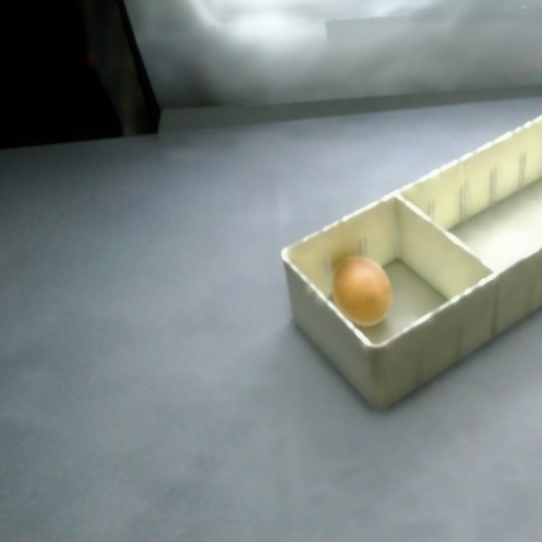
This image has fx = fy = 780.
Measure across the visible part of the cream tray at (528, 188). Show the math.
Actual size ≈ 13.5 cm
Edge pixels: (430, 173), (524, 316)
Apparent size = √((524 − 430)² + (316 − 173)²) = 171 px
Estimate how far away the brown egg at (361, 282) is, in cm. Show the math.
Actual size ≈ 5.1 cm
Edge pixels: (361, 257), (361, 323)
Apparent size = 323 − 257 = 66 px
Depth = focal length × actual size / apparent size = 780 × 5.1 / 66 = 60.3 cm
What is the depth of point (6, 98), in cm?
103.2
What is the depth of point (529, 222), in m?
0.675
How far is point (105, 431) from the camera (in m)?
0.538
